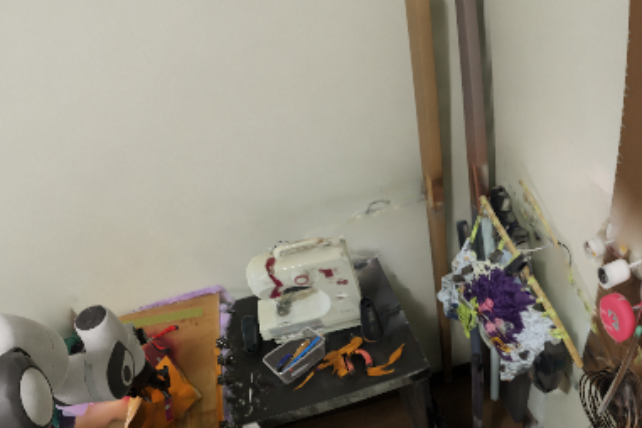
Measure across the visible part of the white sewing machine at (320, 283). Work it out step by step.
True size ~ 25.4 cm
Edges: (258, 298), (355, 276)
Apparent size = sqrt((355 - 258)**2 + (298 - 276)**2) = 99 px
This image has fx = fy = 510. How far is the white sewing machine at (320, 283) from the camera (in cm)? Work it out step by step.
Distance from the camera = focal length * true size / apparent size = 510 * 25.4 / 99 = 130.8 cm
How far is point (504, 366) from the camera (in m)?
1.293
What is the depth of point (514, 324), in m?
1.206
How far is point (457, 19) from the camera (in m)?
1.217
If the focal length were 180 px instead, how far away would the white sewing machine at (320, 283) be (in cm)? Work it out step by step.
Distance from the camera = focal length * true size / apparent size = 180 * 25.4 / 99 = 46.2 cm
